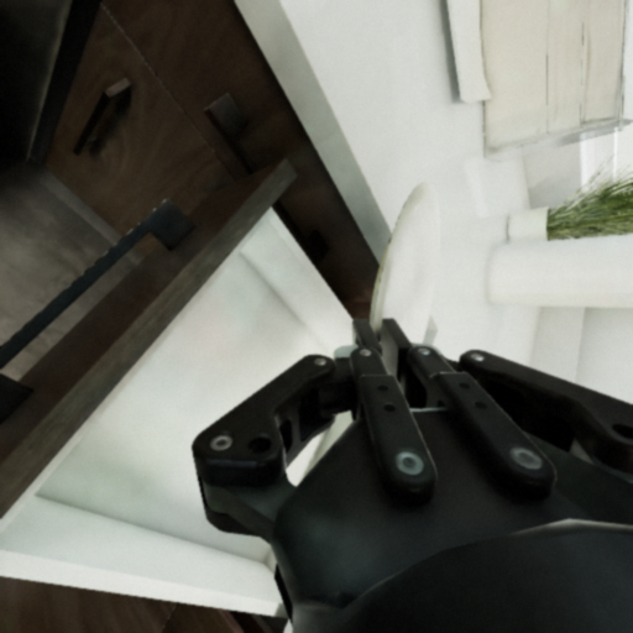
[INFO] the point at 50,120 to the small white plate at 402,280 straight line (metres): 0.683
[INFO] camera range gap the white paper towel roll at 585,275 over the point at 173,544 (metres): 0.164
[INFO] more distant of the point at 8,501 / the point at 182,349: point at 182,349
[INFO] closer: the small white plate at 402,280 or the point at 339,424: small white plate at 402,280
